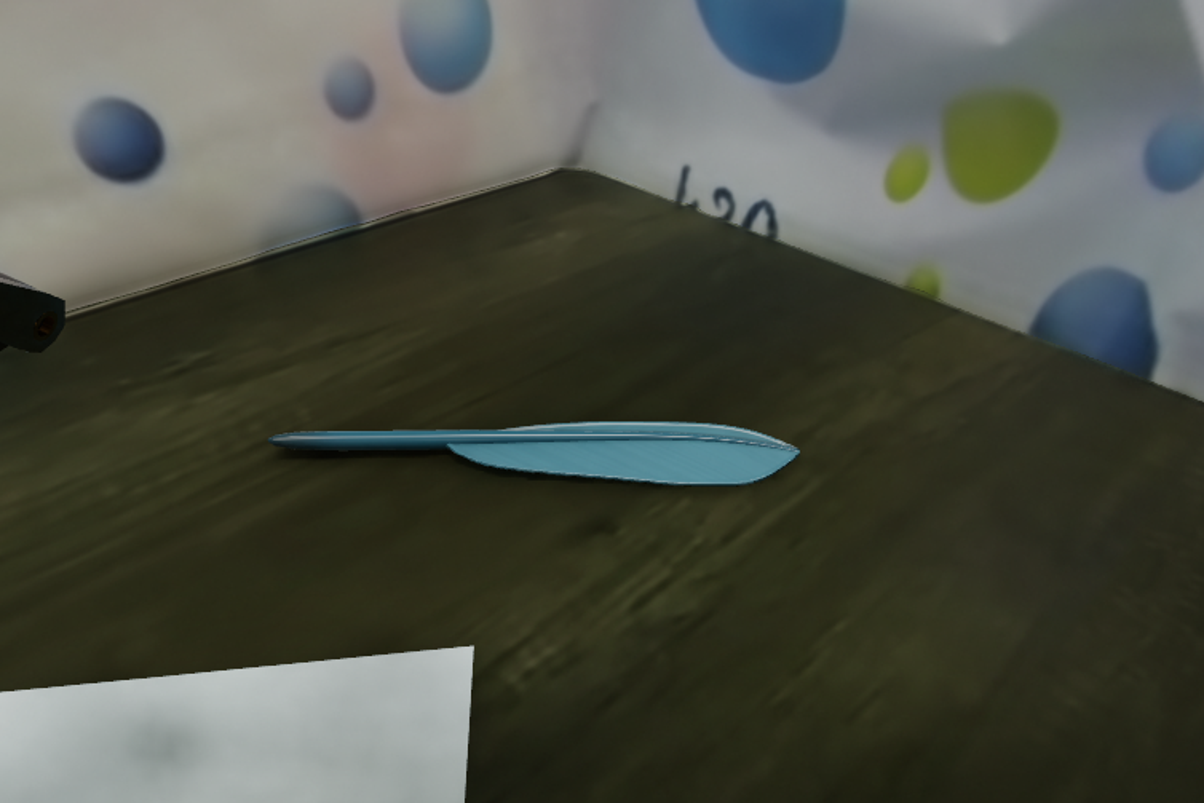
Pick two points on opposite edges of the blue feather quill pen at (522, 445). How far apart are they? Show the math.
True size ≈ 18.9 cm
Opposite edges: (282, 434), (793, 459)
Size in the image = sqrt((793 - 282)^2 + (459 - 434)^2) = 512 px
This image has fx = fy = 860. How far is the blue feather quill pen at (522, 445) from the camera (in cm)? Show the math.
Distance = focal length * true size / size in the image = 860 * 18.9 / 512 = 31.7 cm
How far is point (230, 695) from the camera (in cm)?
23.7
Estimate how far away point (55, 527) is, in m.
0.287
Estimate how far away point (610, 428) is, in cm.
33.6
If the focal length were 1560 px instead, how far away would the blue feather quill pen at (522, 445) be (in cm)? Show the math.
Distance = focal length * true size / size in the image = 1560 * 18.9 / 512 = 57.6 cm
